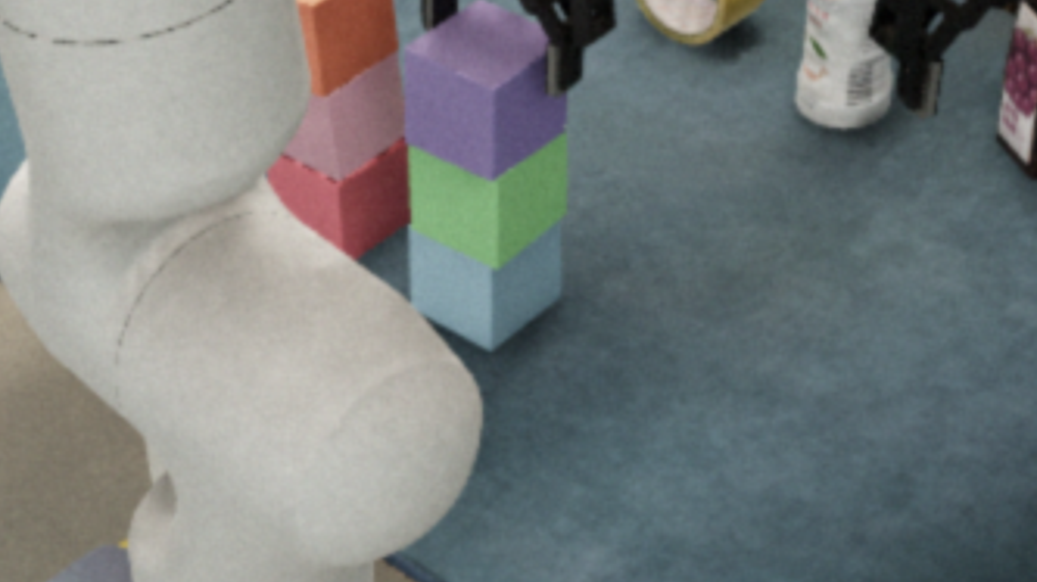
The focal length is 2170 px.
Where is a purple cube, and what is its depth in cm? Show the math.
Position in the image: (462, 88)
Edge pixels: (436, 25), (522, 160)
Size in pixels = √((522 - 436)² + (160 - 25)²) = 160 px
Physical size ≈ 9.6 cm
Distance = focal length × physical size / size in pixels = 2170 × 9.6 / 160 = 130.2 cm
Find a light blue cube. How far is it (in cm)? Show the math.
Position in the image: (530, 291)
Edge pixels: (411, 288), (560, 285)
Size in pixels = √((560 - 411)² + (288 - 285)²) = 149 px
Physical size ≈ 9.7 cm
Distance = focal length × physical size / size in pixels = 2170 × 9.7 / 149 = 141.3 cm
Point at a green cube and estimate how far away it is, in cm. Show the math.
Position in the image: (527, 210)
Edge pixels: (411, 212), (566, 197)
Size in pixels = √((566 - 411)² + (212 - 197)²) = 156 px
Physical size ≈ 9.7 cm
Distance = focal length × physical size / size in pixels = 2170 × 9.7 / 156 = 134.9 cm
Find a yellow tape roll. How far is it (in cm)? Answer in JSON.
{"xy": [696, 17], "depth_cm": 164.1}
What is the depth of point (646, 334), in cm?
139.1
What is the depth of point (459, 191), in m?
1.330
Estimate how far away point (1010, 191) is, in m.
1.464
